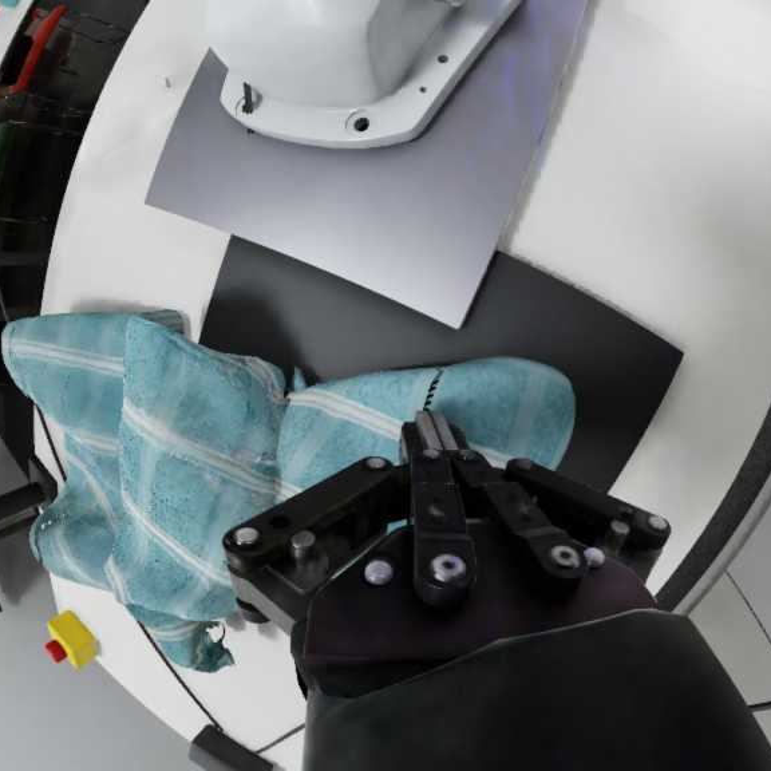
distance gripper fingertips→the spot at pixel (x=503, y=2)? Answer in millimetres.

233 mm

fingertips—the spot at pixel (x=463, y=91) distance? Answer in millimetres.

174 mm

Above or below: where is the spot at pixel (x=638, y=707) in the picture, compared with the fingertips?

Below

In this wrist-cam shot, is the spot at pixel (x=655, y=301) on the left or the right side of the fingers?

Right

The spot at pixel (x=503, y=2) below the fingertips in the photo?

No

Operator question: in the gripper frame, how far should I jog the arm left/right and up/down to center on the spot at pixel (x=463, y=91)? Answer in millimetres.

25 mm right and 166 mm up

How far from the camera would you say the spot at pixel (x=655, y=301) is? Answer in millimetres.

159 mm

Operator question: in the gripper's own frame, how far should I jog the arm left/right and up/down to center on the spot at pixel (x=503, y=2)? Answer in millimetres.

48 mm right and 225 mm up

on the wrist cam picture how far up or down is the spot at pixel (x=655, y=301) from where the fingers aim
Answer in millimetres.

63 mm up

